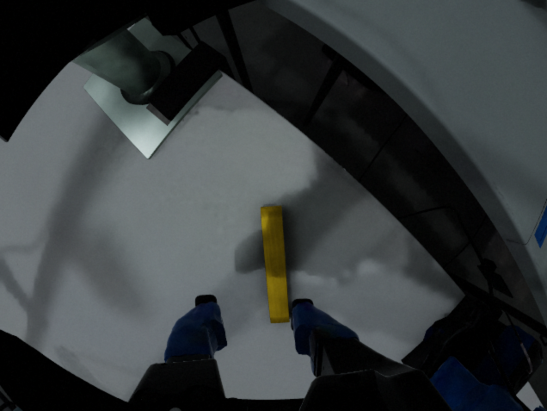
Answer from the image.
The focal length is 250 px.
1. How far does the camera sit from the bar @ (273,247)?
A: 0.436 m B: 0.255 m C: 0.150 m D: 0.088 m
C: 0.150 m
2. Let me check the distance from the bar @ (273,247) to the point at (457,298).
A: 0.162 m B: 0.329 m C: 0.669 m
A: 0.162 m
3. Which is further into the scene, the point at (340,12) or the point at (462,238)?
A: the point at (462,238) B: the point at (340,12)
A: the point at (462,238)
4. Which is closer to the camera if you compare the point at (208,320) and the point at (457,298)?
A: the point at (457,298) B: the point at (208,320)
B: the point at (208,320)
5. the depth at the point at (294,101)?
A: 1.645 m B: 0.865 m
B: 0.865 m
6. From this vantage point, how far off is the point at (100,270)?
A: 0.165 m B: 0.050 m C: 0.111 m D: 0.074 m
A: 0.165 m
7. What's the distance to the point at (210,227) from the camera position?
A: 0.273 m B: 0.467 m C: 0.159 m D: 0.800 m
C: 0.159 m
